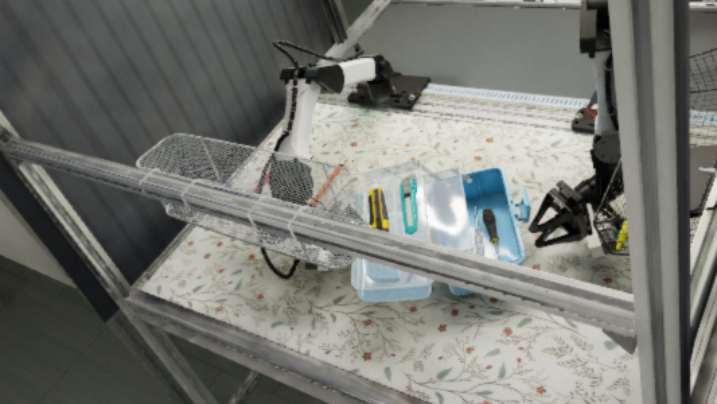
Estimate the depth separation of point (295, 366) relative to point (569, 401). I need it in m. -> 0.21
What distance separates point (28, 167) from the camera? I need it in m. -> 1.39
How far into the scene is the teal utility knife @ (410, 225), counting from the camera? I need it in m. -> 1.31
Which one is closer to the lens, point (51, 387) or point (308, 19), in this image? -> point (308, 19)
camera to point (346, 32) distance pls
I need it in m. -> 2.20
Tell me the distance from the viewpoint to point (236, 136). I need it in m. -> 1.88
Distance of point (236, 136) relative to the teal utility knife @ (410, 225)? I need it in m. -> 0.74
